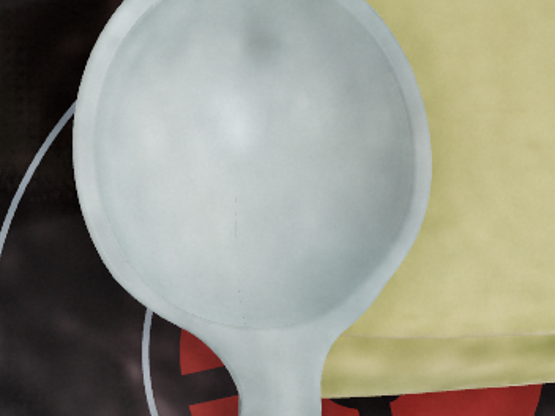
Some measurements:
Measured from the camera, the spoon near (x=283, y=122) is 12 cm away.
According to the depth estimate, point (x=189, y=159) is 12 cm from the camera.
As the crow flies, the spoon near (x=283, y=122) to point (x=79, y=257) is 4 cm.
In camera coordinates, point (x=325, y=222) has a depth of 12 cm.
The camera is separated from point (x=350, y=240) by 12 cm.
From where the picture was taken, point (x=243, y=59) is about 12 cm away.
